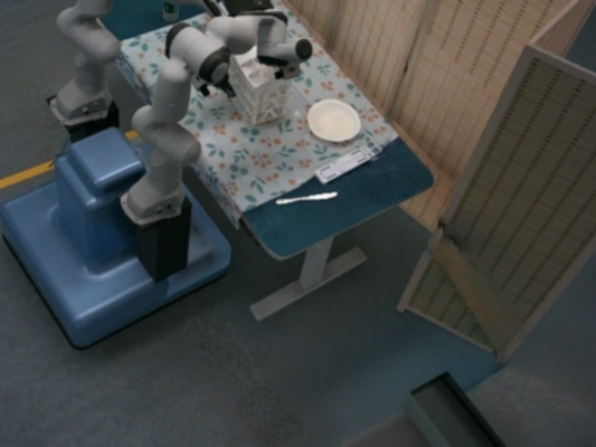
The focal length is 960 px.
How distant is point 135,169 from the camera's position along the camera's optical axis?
3389 mm

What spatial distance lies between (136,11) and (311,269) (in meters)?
1.252

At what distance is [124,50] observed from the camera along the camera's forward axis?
371.3 centimetres

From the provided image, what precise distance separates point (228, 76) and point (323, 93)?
451mm

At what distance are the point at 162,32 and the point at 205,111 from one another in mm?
426

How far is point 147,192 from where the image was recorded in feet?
10.617

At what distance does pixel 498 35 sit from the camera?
3368mm

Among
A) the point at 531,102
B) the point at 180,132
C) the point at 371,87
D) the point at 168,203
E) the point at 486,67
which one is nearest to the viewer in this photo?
the point at 531,102

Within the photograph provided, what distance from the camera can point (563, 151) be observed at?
287.9 centimetres

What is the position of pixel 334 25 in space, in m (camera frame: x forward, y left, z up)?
(4.158, -0.159, 0.857)

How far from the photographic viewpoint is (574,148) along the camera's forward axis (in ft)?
9.335

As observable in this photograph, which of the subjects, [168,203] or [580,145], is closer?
[580,145]

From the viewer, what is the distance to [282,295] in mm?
4017

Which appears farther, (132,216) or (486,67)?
(486,67)

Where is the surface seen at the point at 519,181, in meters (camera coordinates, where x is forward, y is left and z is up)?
(3.079, -0.706, 0.134)

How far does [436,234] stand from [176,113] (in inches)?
44.17

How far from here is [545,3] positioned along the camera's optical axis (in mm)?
3161
